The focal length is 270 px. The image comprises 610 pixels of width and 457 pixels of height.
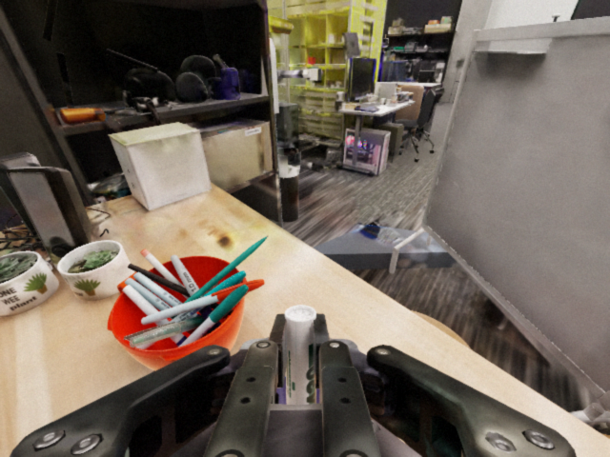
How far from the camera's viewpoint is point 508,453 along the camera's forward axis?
59 millimetres

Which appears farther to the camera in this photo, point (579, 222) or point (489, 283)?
point (489, 283)

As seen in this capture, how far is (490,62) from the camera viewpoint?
1.23 meters

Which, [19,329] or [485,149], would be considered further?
[485,149]

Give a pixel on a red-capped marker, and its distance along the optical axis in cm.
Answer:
[200, 304], 28.8 cm

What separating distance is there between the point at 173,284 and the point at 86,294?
16.8 centimetres

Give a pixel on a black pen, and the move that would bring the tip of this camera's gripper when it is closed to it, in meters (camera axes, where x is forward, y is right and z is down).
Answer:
(171,287), offset (0.168, -0.160, 0.011)

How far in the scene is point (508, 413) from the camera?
0.07m

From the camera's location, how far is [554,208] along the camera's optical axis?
1.03 m

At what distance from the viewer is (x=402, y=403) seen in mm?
104

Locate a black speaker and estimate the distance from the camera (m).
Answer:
(54, 188), 0.390 m

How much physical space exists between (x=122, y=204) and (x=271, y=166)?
947 mm

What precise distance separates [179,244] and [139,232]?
0.10m

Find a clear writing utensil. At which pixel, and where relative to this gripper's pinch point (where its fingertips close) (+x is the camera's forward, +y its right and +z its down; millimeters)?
(180, 328), offset (126, -128, 46)

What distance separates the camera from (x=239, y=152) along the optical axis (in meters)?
1.30

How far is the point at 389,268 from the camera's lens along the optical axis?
1.85 meters

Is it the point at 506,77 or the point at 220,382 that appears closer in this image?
the point at 220,382

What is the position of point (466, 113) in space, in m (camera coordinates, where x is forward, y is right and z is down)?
(1.402, 0.850, -0.604)

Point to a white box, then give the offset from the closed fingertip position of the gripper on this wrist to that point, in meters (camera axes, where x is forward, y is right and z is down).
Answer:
(182,173), offset (0.486, -0.292, -0.191)

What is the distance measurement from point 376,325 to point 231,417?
1.070ft

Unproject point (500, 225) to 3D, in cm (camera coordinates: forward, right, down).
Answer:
(127.7, 93.8, -1.6)

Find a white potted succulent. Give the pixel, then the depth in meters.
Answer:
(108,266), 0.381 meters

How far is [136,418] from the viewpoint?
7.6 cm
